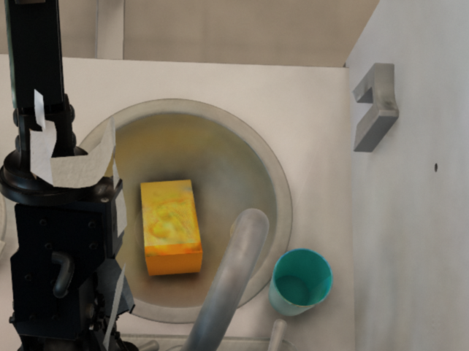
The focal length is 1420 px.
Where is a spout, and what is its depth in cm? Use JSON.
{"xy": [234, 276], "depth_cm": 81.2}
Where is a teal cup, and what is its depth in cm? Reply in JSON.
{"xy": [297, 272], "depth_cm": 97.9}
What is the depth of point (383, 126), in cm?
89.8
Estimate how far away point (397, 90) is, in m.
0.89
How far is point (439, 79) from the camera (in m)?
0.80
